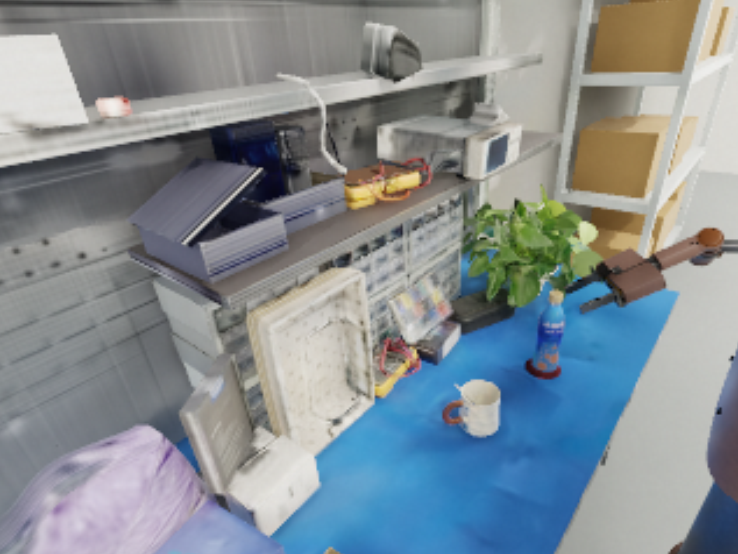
I want to know how far the small white box at (287, 464) is from the camera. Answer in metres. Format: JSON
Answer:
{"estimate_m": 0.786}
What's the z-distance of point (622, 287) from the camera? Answer in metres. Format: JSON
Answer:
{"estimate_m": 0.930}
Is point (341, 422) nearer than 0.6 meters to the camera or not? Format: JSON
Answer:
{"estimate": false}
Calculate the distance from the purple bag at (89, 543) to the small white box at (287, 464). Answer in metres. Format: JSON
Answer:
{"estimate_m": 0.306}
